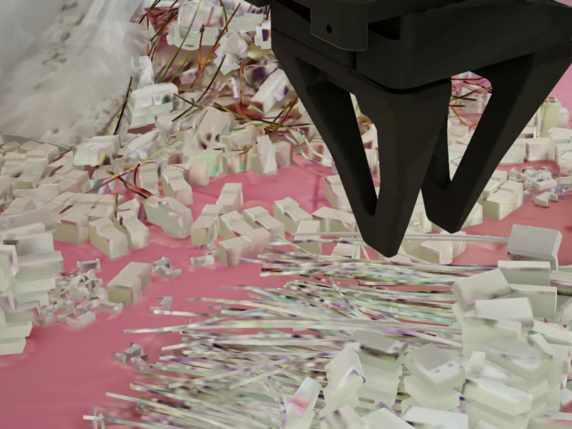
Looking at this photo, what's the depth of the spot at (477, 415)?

Approximately 40.1 centimeters.

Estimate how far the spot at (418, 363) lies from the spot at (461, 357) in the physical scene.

About 2.5 centimeters apart.

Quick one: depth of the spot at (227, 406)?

Somewhere near 43.7 centimeters.

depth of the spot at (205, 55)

Somewhere near 78.7 centimeters.

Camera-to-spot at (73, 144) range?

Looks like 70.6 centimeters.

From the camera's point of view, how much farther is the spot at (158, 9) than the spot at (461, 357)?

Estimated 42.4 centimeters.

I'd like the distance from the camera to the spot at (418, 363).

Close to 40.1 centimeters.

